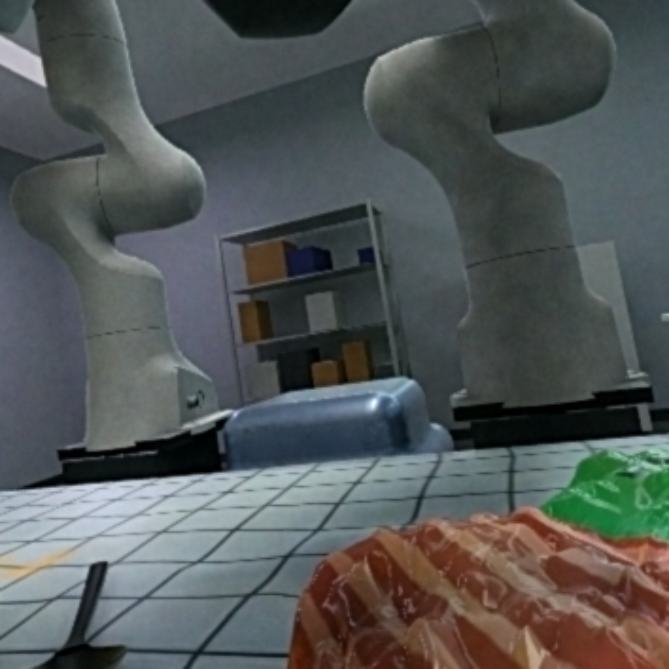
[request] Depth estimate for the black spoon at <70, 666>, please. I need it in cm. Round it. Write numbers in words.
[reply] Eighteen centimetres.
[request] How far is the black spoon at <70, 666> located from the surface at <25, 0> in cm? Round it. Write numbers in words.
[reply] Nineteen centimetres.
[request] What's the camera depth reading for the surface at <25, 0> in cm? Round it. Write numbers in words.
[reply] Thirteen centimetres.
